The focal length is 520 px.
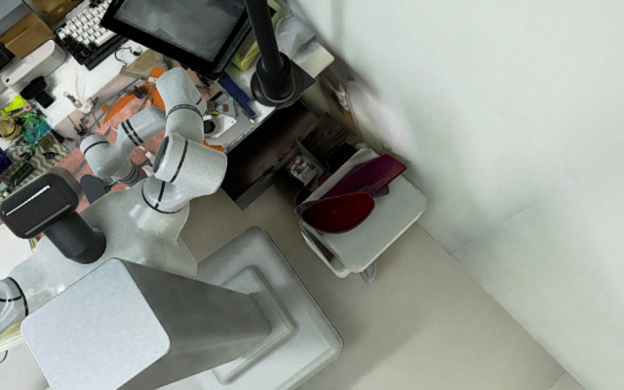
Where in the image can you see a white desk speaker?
[19,73]

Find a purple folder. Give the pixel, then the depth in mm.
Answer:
[373, 175], 1603 mm

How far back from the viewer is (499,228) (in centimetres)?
145.7

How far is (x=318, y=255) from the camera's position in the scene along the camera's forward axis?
2.119 metres

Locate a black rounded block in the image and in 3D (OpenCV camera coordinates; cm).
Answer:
[35, 85], at (-79.8, -31.7, 149.9)

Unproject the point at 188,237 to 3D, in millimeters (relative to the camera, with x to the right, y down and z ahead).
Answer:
(-515, 177, 2169)

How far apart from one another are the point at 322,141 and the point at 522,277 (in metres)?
0.848

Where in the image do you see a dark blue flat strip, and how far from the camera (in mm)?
(230, 84), 1484 mm

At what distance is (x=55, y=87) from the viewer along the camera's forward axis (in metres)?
1.533

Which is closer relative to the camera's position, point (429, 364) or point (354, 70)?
point (354, 70)

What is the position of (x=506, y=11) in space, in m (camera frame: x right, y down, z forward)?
(0.296, -0.280, 0.790)

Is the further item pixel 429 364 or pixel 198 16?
pixel 429 364

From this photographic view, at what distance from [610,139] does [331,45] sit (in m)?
0.842

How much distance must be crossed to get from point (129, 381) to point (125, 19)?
105.1cm

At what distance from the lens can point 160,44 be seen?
1390mm

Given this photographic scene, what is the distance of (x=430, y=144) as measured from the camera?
1.415 meters

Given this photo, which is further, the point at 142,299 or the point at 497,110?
the point at 497,110

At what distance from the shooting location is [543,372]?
196.9cm

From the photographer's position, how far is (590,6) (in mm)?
660

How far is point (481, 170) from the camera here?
127.4cm

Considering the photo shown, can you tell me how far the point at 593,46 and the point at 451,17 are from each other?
0.892ft
